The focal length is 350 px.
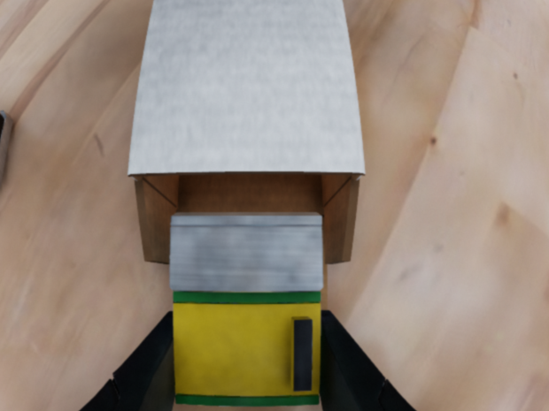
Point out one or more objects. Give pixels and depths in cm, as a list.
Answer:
- heat sink (287, 248): 9.4 cm

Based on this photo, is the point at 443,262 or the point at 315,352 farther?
the point at 443,262

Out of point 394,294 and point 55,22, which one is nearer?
point 394,294

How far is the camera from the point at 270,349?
0.093 meters

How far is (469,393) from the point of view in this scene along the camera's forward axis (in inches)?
5.13

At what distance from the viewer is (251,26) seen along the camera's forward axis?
9.7 cm

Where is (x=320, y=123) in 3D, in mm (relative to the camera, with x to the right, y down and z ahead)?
(12, -22, 91)

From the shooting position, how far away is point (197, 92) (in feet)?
0.299

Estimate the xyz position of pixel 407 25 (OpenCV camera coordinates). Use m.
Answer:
(0.073, -0.099, 0.167)

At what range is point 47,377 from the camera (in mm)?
122

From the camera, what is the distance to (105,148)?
144 millimetres

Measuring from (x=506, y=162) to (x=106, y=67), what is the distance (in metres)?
0.207

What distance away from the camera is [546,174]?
0.154m

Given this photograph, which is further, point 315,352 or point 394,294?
point 394,294

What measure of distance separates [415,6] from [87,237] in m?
0.210

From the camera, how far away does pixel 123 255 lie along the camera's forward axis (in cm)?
13.5

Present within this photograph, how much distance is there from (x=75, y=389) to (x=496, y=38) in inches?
11.57
